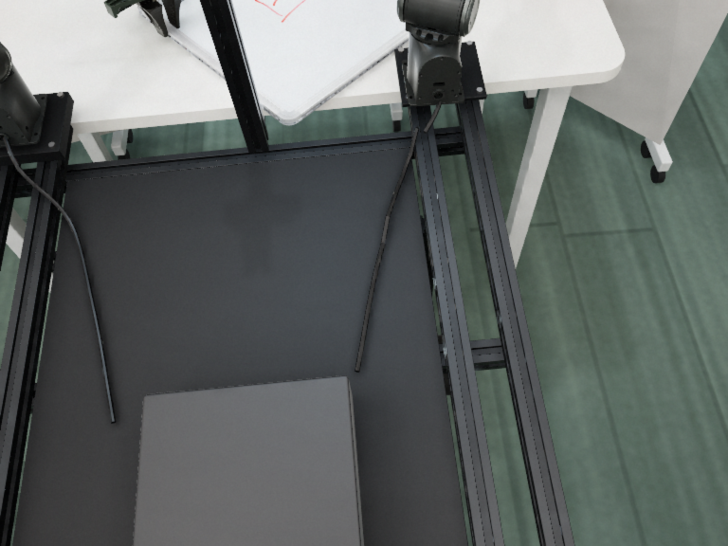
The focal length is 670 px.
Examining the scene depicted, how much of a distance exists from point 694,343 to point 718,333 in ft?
0.225

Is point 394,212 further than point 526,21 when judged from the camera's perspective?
No

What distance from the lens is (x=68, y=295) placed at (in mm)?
889

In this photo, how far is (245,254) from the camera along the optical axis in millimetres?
904

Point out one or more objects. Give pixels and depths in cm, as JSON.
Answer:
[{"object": "cable", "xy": [77, 239], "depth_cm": 92.0}]

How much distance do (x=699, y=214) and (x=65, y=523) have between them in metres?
1.675

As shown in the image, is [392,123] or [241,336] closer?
[241,336]

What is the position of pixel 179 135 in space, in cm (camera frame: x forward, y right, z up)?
(200.8, -55.3, 41.3)

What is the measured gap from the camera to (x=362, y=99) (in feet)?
3.399

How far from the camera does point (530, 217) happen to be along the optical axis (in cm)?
144.1

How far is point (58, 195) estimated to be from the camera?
960mm

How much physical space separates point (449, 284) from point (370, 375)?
153mm

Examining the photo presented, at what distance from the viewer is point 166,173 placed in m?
0.974

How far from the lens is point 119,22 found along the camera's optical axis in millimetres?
1135

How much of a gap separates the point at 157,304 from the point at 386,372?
0.313m

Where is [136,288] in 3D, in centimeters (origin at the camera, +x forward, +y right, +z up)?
(88.9, -30.2, -2.1)

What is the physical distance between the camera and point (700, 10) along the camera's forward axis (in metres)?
1.478

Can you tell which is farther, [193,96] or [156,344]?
[193,96]
